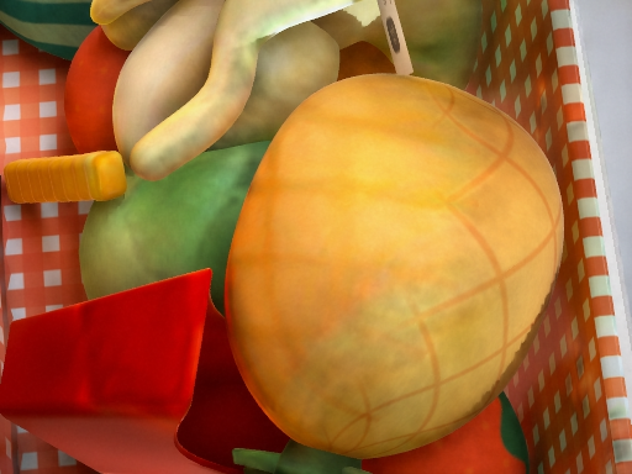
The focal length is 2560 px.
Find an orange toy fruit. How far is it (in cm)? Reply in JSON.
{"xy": [400, 351], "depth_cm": 60.4}
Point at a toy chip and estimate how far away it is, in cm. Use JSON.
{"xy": [63, 173], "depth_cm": 68.7}
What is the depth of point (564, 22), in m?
0.653
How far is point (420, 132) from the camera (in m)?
0.617
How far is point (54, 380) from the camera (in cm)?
64.6
